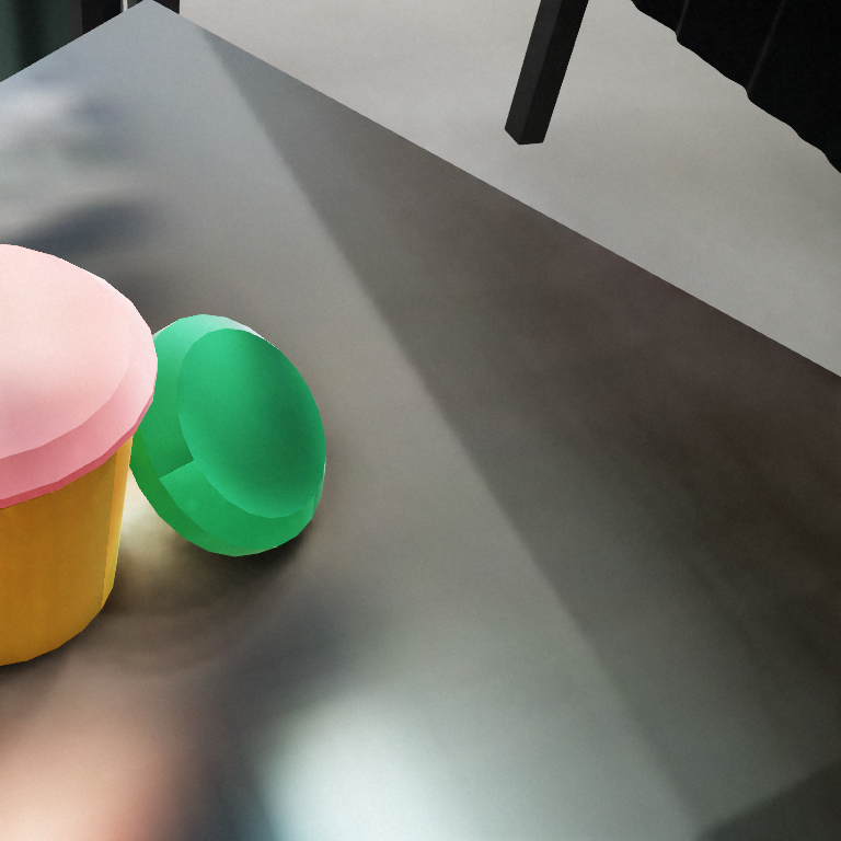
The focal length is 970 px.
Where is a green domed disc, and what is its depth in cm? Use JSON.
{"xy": [266, 453], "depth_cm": 20.2}
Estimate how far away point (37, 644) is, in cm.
18.2
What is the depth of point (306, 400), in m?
0.22
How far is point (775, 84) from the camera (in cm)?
119.8
